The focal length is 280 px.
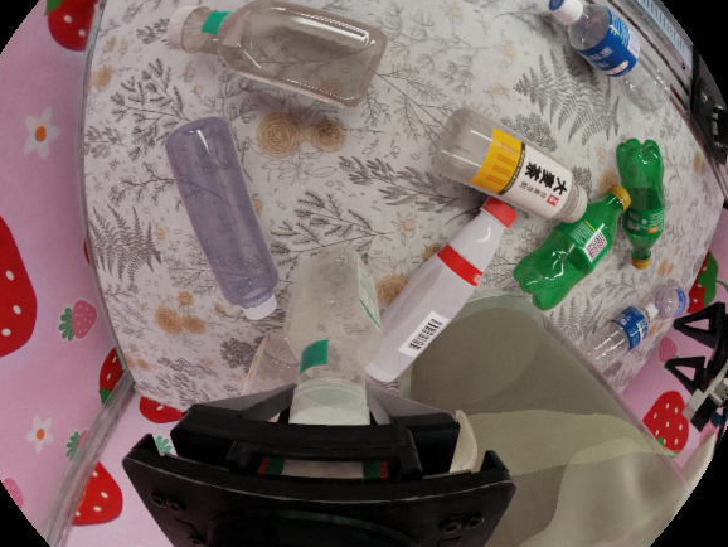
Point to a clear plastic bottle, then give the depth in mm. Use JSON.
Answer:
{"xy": [326, 306], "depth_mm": 167}

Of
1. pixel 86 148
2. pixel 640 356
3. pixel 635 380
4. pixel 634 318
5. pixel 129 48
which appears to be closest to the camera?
pixel 129 48

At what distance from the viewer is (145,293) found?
274 millimetres

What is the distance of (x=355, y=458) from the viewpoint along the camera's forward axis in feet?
0.192

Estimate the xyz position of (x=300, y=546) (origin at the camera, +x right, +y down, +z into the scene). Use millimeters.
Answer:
(-11, 53, 35)

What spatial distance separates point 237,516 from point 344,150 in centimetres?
23.5

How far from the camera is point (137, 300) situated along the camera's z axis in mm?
279

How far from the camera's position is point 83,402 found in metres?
0.268

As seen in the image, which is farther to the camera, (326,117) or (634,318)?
(634,318)

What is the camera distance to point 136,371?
0.347m

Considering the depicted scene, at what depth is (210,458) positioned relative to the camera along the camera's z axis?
0.060 metres

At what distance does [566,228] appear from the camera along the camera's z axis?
22.4 cm

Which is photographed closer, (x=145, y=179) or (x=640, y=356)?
(x=145, y=179)

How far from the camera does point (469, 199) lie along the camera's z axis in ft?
0.792

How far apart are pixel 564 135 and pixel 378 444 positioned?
0.305m

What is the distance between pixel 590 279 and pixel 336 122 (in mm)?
360

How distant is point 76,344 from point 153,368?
142 mm

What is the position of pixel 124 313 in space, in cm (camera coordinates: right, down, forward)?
(-33.1, 5.8, 28.8)
